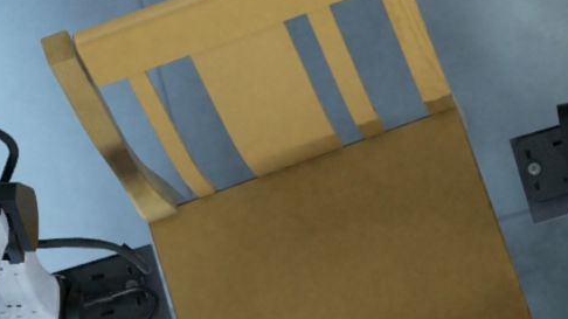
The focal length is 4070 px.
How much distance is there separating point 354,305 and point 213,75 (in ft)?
1.377

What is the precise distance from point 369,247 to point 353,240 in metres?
0.021

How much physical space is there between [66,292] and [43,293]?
9.7 centimetres

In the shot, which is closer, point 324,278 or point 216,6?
point 216,6

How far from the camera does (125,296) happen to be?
169.56 inches

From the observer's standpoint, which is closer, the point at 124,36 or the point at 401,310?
the point at 124,36

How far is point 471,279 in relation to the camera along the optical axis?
4627 mm

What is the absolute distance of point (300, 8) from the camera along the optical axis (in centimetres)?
427.2

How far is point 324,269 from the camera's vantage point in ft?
15.251

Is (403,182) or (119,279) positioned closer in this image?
(119,279)

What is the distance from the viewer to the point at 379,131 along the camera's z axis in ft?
15.251

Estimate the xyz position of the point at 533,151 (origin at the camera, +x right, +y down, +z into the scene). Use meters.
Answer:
(0.263, -0.009, 4.281)

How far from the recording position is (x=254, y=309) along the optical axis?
4.651 meters

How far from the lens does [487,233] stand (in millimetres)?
4633

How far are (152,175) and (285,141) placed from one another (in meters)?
0.158

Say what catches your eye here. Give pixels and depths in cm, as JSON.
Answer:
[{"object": "wooden chair", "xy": [276, 256], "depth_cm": 465.7}]

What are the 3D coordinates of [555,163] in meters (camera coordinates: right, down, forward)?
(0.286, 0.004, 4.276)

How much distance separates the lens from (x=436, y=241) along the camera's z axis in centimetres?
463.9
